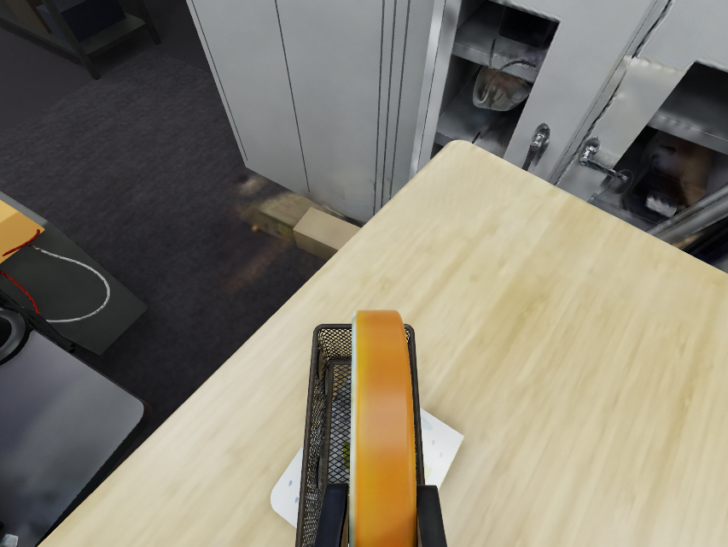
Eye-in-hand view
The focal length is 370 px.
What is the distance between the camera and the black mesh organizer located at <325, 374> (centimetres)? Answer in JSON.
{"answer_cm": 24.6}
Determine the additional camera distance of the surface at <184, 365> over the surface at <725, 302>. Answer in centimetres. Answer in JSON.
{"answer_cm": 94.7}
distance from the black mesh organizer located at <325, 374> to the orange round toy located at <395, 491> (centimetres)? Answer in JSON.
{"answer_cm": 14.0}
Which lies at a shorter distance from the camera: the orange round toy located at <395, 491> or the surface at <336, 465>? Answer in JSON.
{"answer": "orange round toy located at <395, 491>"}
what depth is the surface at <127, 354> at
Answer in centimetres. Answer in JSON.
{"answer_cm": 127.8}
Which one is more distant from the lens: the surface at <640, 374> or the surface at <615, 32>? Answer in JSON.
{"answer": "surface at <615, 32>"}
